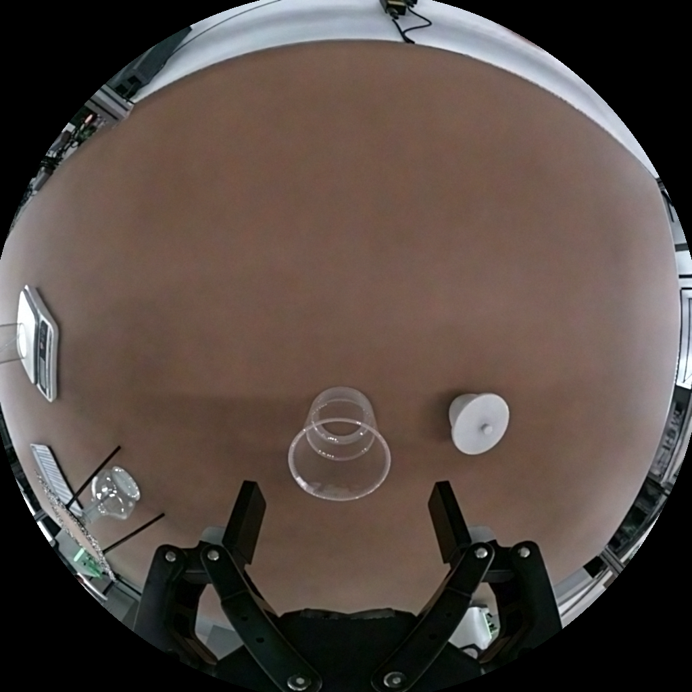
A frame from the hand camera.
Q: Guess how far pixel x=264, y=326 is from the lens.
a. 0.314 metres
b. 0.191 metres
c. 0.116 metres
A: b
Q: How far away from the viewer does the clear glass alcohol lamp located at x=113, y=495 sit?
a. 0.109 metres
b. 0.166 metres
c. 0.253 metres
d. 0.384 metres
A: b
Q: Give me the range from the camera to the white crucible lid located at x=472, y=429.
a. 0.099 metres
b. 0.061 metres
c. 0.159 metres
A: c
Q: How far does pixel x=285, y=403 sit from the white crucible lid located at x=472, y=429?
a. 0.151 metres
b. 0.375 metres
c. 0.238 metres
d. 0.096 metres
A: a
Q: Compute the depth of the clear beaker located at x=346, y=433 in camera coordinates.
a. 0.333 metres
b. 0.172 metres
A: b
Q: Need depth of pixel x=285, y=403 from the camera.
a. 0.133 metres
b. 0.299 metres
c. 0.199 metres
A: c
